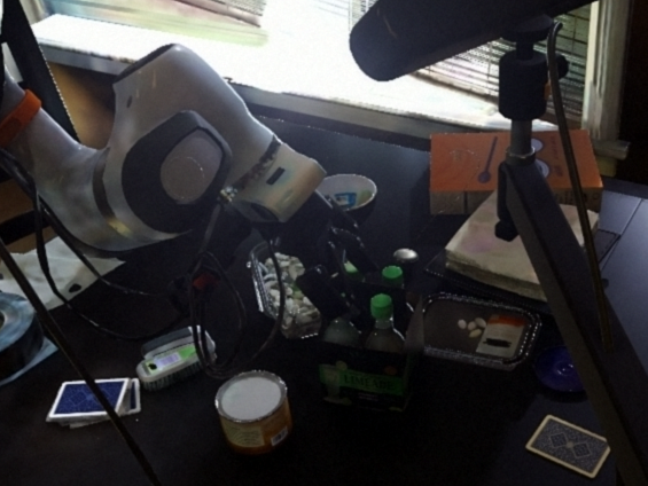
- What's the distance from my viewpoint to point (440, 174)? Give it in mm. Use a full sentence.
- The distance from the camera to point (440, 174) is 1386 mm.
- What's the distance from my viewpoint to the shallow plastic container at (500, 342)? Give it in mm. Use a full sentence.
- The distance from the camera to the shallow plastic container at (500, 342) is 1095 mm.
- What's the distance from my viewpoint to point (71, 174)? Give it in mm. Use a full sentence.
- The distance from the camera to point (71, 174) is 766 mm.
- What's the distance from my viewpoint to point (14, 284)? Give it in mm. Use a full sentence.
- The distance from the camera to point (14, 284) is 1337 mm.
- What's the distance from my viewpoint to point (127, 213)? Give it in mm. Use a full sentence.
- The distance from the camera to point (127, 213) is 701 mm.
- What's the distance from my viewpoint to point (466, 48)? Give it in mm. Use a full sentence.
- The distance from the camera to point (466, 48) is 382 mm.
